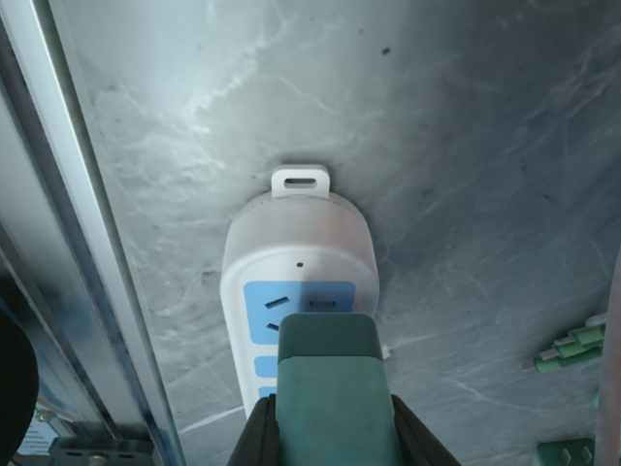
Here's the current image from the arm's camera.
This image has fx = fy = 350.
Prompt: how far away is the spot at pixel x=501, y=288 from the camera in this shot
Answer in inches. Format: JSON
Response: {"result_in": 6.1}

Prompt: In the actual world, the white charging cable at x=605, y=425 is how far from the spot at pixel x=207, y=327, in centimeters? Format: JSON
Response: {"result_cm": 14.7}

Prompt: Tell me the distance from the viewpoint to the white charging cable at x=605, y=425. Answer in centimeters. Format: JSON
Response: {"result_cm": 7.2}

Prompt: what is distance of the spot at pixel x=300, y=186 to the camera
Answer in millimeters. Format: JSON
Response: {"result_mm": 109}

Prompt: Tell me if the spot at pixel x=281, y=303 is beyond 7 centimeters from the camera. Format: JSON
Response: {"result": true}

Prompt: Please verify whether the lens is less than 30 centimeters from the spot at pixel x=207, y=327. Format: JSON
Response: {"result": true}

